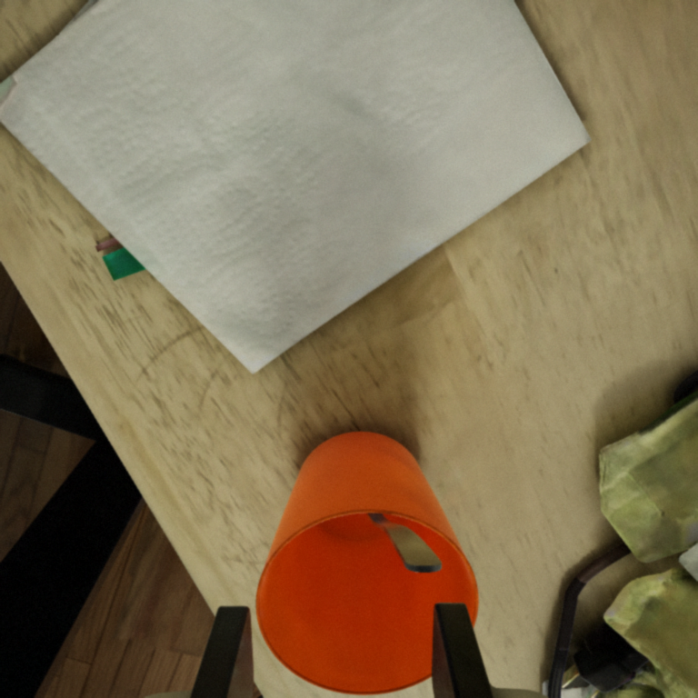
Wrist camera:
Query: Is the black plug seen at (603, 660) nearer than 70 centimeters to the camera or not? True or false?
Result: true
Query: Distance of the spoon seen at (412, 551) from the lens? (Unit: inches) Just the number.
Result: 6.7
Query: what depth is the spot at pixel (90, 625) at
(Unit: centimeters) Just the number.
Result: 145.7
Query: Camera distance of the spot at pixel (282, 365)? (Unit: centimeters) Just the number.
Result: 30.1
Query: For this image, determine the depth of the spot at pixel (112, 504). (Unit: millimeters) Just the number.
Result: 1037
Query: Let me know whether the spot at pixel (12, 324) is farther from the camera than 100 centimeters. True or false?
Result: true
